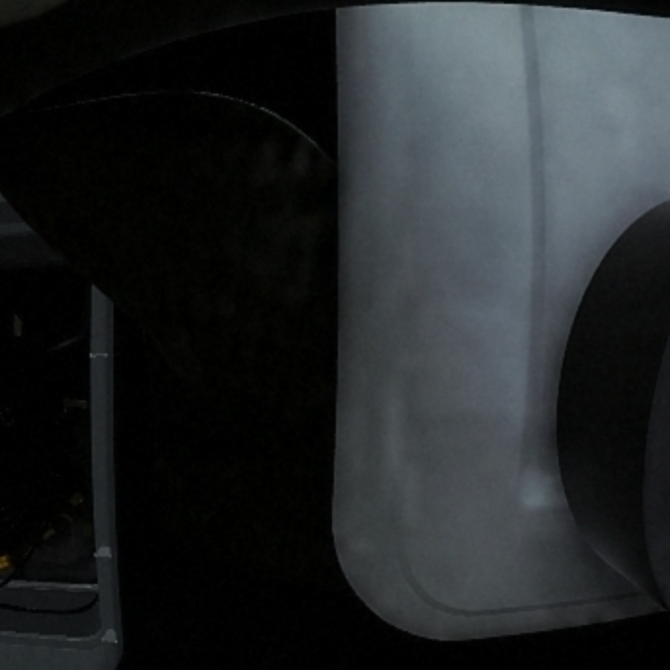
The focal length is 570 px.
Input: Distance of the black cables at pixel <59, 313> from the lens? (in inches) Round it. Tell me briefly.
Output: It's roughly 19 inches from the lens.
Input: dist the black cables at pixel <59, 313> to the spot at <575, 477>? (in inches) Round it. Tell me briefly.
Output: I get 18 inches.
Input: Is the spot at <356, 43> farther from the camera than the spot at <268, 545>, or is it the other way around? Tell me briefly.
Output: The spot at <268, 545> is further.
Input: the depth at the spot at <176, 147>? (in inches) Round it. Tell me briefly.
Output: Around 6 inches.
